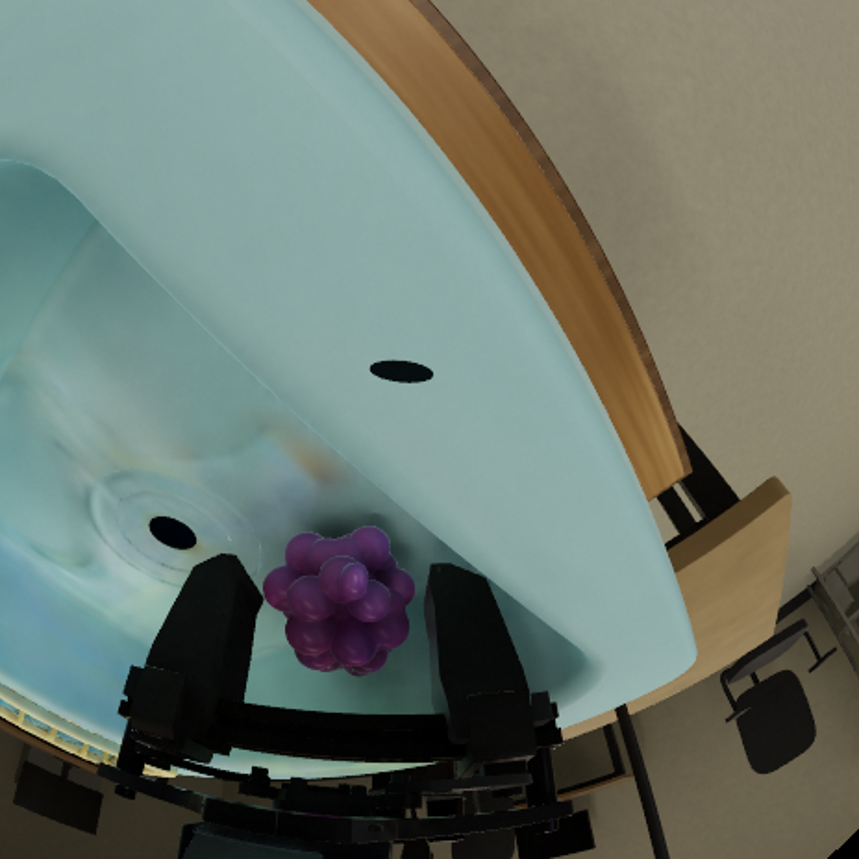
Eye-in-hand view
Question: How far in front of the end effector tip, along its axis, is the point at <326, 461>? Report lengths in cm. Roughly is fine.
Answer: Roughly 2 cm ahead of the tips.

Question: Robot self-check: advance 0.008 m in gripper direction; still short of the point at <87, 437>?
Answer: yes

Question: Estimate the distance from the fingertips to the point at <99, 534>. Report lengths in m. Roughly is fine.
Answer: The point at <99, 534> is 0.10 m away.

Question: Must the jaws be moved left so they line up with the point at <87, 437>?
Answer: yes

